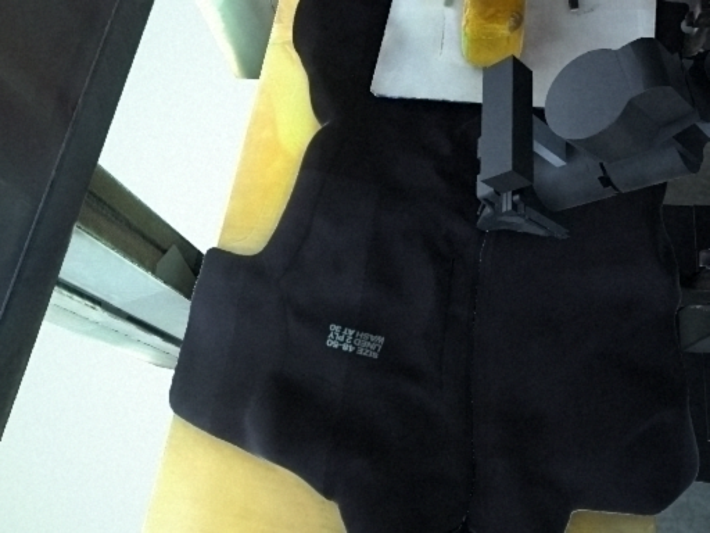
Prompt: Quick one: depth of the surface at (588, 161)?
Response: Looking through the camera, the surface at (588, 161) is about 410 mm away.

Prompt: Quick one: depth of the surface at (262, 465)?
Response: Looking through the camera, the surface at (262, 465) is about 548 mm away.

Prompt: Quick one: depth of the surface at (402, 201)?
Response: Looking through the camera, the surface at (402, 201) is about 585 mm away.

Prompt: Quick one: depth of the surface at (709, 235)?
Response: Looking through the camera, the surface at (709, 235) is about 1147 mm away.

Prompt: Quick one: depth of the surface at (337, 77)?
Response: Looking through the camera, the surface at (337, 77) is about 644 mm away.

Prompt: Quick one: depth of the surface at (247, 299)?
Response: Looking through the camera, the surface at (247, 299) is about 583 mm away.

